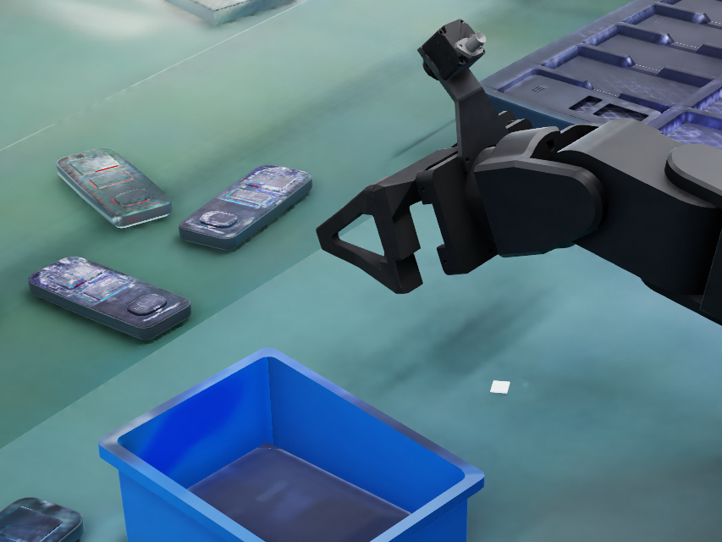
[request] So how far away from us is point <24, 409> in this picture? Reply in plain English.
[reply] I'd estimate 1.29 m.
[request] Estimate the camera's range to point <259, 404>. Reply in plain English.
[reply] Maybe 1.18 m.
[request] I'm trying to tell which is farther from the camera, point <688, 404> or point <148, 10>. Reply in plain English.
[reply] The farther one is point <148, 10>.
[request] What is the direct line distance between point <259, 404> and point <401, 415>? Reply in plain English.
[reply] roughly 0.11 m
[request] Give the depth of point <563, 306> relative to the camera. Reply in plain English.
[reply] Approximately 1.36 m.
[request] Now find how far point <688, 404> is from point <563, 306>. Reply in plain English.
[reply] Somewhere around 0.14 m.
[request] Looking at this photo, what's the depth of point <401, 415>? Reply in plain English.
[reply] Somewhere near 1.25 m.
